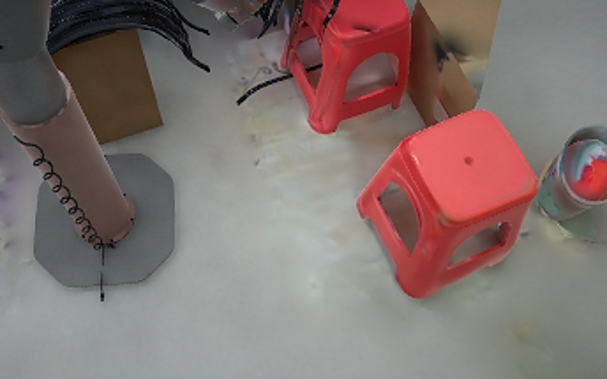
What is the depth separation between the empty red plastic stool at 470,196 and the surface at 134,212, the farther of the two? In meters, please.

0.42 m

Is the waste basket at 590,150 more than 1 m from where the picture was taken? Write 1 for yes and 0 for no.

1

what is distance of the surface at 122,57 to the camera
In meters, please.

2.01 m

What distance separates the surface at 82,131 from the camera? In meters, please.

1.66 m

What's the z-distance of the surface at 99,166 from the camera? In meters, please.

1.85 m

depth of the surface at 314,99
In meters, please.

2.37 m

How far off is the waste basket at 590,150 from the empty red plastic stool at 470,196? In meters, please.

0.62 m

